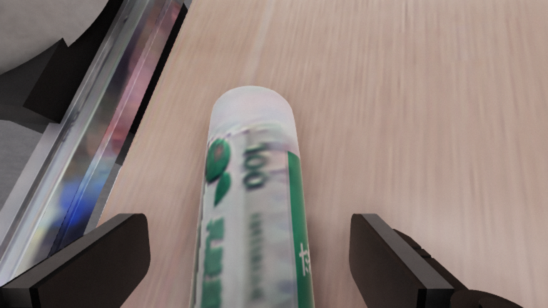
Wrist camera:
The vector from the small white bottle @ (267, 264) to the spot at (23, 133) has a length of 156.2cm.
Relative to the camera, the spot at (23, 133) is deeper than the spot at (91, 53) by 95.2cm.
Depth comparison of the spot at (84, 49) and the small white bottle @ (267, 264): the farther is the spot at (84, 49).
